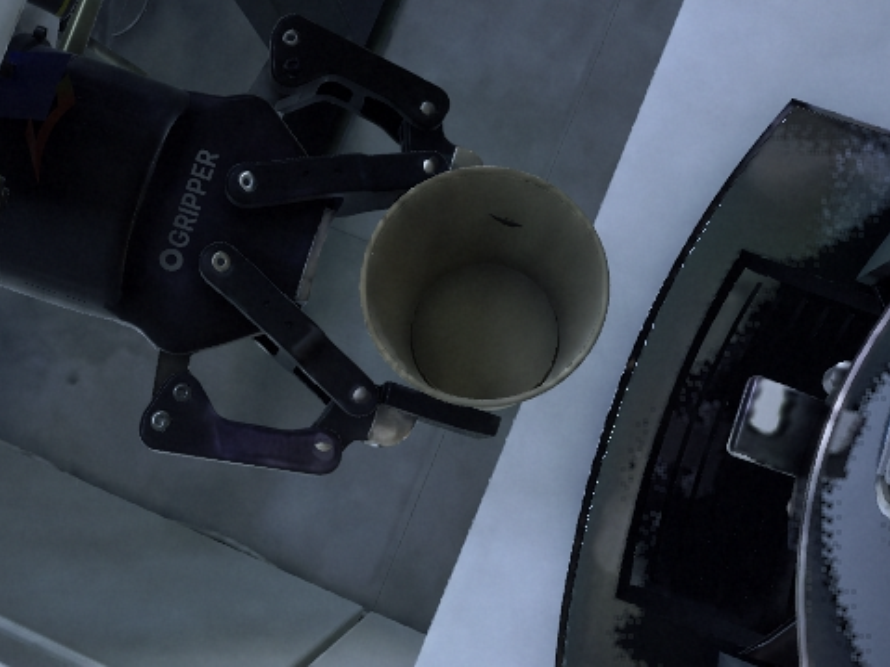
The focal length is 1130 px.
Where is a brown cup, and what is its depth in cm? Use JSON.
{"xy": [465, 274], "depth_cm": 38.5}
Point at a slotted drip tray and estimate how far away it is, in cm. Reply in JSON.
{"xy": [738, 549], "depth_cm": 42.7}
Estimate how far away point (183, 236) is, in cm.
33.5
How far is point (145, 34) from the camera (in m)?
1.450
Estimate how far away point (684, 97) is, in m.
0.496
